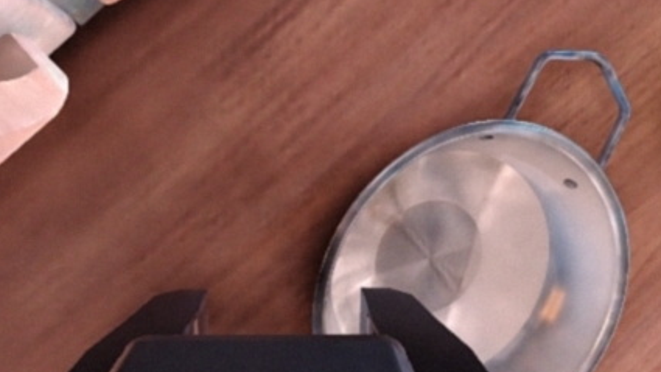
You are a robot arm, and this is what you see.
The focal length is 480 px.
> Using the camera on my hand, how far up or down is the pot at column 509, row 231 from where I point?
up 8 mm
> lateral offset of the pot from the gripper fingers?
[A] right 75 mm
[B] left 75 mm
[A]
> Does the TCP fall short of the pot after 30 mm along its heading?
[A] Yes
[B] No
[A]
